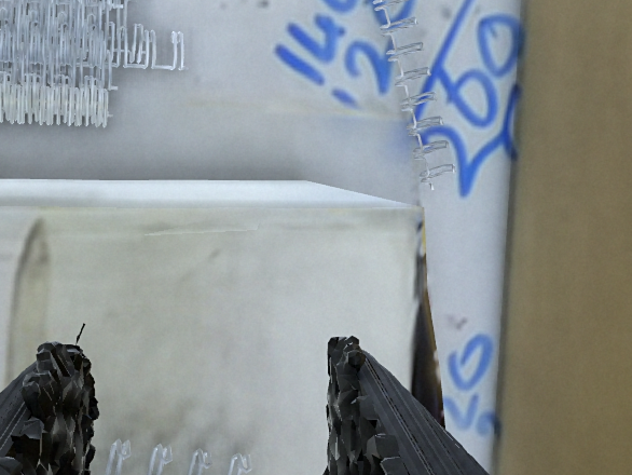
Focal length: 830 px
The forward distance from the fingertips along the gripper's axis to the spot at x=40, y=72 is 16.0 cm.
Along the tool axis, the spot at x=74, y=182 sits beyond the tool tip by 13.3 cm.
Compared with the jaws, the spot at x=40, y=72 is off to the left.
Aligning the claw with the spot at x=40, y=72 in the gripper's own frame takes 5.3 cm left and 2.7 cm down.
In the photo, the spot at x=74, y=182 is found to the left of the gripper.
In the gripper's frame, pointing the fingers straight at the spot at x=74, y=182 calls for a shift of 4.0 cm left and 5.0 cm down.
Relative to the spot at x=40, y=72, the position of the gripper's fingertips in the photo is lower.
